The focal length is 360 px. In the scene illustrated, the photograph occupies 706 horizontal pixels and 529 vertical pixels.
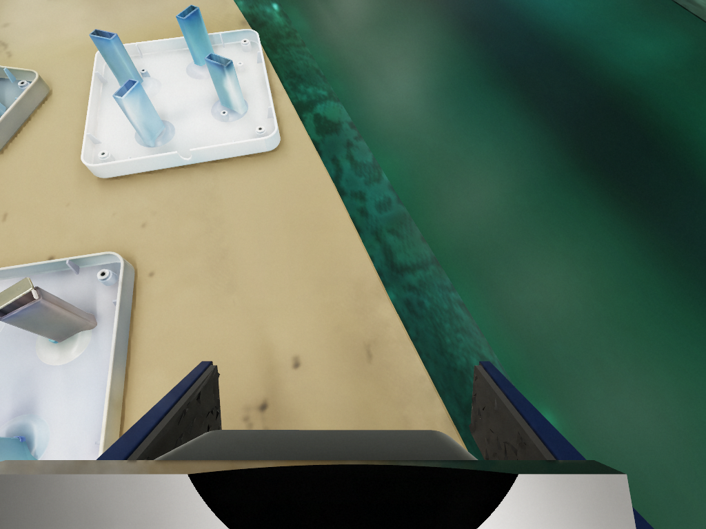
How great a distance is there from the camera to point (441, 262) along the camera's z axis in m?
0.246

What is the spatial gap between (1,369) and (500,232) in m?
0.319

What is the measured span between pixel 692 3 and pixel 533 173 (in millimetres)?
345

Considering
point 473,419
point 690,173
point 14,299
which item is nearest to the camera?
point 473,419

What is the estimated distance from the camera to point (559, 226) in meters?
0.260

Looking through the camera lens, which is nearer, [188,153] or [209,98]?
[188,153]

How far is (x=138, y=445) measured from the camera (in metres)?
0.080

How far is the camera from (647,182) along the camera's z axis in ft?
0.921

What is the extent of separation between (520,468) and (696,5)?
613 millimetres

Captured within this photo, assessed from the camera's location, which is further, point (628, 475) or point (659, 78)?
point (659, 78)

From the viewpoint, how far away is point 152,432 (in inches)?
3.32

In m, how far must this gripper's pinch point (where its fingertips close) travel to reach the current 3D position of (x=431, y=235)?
0.160

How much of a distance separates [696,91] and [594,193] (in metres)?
0.181

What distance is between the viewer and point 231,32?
1.079 ft

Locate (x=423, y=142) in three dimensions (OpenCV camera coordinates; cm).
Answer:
(5.9, -10.2, 29.8)

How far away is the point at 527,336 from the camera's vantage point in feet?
0.729

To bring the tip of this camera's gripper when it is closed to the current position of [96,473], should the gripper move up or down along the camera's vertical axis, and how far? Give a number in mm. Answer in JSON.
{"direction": "up", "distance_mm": 38}

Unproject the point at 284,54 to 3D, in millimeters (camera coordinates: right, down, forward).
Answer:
(-66, -202, 342)

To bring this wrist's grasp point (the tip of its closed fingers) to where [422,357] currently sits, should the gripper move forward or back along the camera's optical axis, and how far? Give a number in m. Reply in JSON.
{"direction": "forward", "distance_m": 0.088}

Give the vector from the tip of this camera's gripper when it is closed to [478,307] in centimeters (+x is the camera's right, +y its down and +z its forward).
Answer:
(8.3, -1.8, 10.8)

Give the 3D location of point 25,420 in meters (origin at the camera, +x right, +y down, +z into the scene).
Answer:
(-0.170, 0.081, 0.185)

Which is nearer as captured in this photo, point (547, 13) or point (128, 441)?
point (128, 441)

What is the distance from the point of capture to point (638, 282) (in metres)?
0.240

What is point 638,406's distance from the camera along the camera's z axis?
204mm

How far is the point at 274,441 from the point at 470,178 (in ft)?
0.933

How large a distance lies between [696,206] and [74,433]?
434 millimetres

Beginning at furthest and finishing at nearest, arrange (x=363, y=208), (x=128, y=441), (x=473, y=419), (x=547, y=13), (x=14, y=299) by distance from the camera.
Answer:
(x=547, y=13) > (x=363, y=208) > (x=14, y=299) > (x=473, y=419) > (x=128, y=441)
